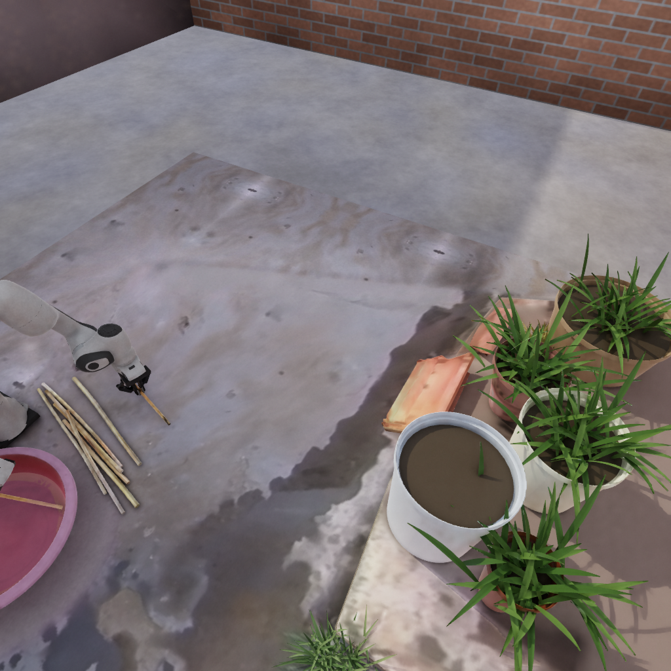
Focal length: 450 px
How far do you reckon the surface at x=129, y=628 is from the orange brick at pixel x=428, y=391, in meters? Tell me briefly. Estimated: 1.19 m.
camera to the surface at x=329, y=212 distance pls
Answer in meters. Tell me briefly. Approximately 2.58 m.
What's farther from the viewpoint: the orange brick at pixel x=428, y=391 or the brown potted plant at pixel x=504, y=579? Tell me briefly. the orange brick
What depth would a depth sensor at the camera report for the cream potted plant at pixel x=576, y=432, in meters? Tell me briefly. I'd estimate 1.33 m.
